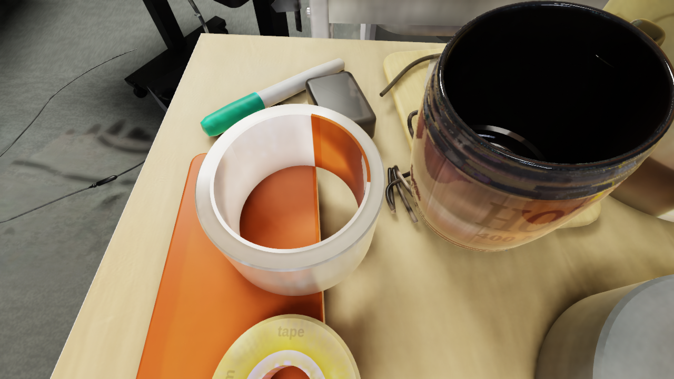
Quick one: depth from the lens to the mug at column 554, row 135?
About 0.19 metres.
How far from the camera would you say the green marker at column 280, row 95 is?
About 0.27 metres.
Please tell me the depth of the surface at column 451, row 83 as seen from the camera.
About 0.18 metres.
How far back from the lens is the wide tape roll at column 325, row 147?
About 0.19 metres.
